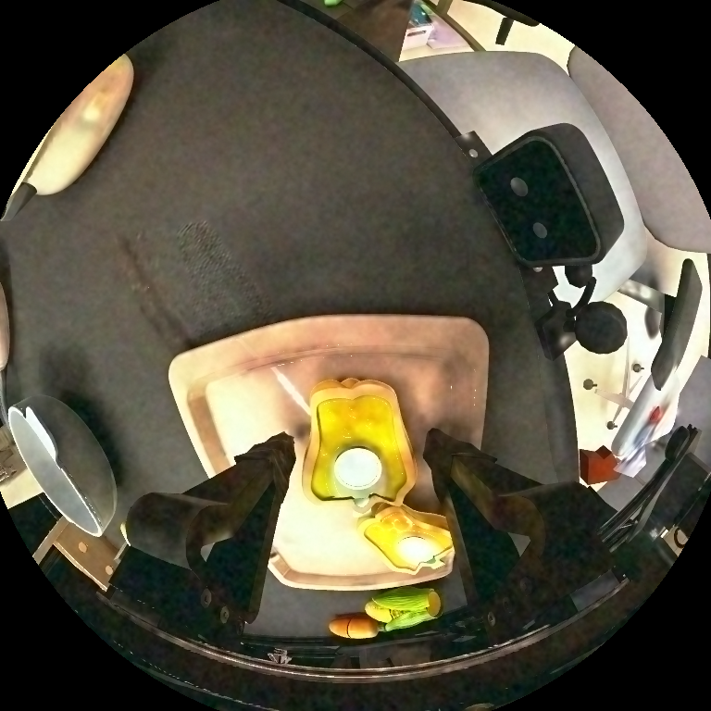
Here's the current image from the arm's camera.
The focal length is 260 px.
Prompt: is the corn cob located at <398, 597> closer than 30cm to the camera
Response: Yes

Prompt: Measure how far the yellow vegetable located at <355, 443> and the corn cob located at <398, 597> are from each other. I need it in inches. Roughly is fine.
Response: 8

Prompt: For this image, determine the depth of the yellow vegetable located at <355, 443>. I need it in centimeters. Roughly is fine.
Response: 10

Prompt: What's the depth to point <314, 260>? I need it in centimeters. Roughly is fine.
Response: 10

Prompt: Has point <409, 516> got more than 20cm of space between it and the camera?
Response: No

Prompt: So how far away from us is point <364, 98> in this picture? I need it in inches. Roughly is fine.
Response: 3

